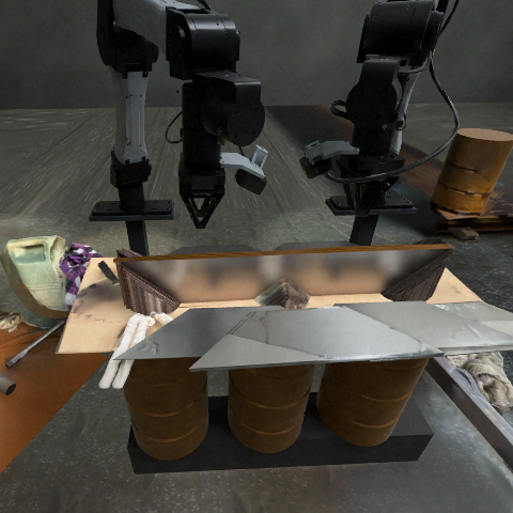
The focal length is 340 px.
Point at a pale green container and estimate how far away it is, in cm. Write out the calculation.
Pixel: (25, 254)
Endpoints: (31, 237), (36, 315)
Size in pixels = sqrt((36 - 31)**2 + (315 - 237)**2) = 78 px
Physical size ~ 26.9 cm
Distance = focal length * physical size / size in pixels = 340 * 26.9 / 78 = 117.3 cm
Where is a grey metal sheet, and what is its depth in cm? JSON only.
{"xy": [453, 328], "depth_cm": 46.7}
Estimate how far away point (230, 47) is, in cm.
41.4
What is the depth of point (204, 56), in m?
0.40
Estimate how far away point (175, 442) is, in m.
0.69
